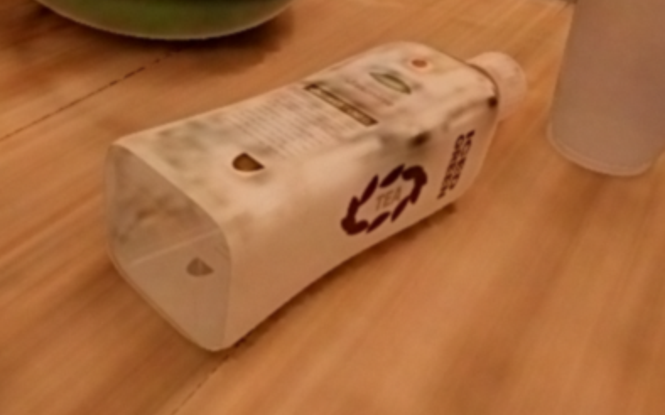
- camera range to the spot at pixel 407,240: 29.8 cm
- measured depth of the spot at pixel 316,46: 43.3 cm
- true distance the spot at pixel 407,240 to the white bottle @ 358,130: 7.0 cm
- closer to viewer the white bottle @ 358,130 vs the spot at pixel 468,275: the white bottle @ 358,130
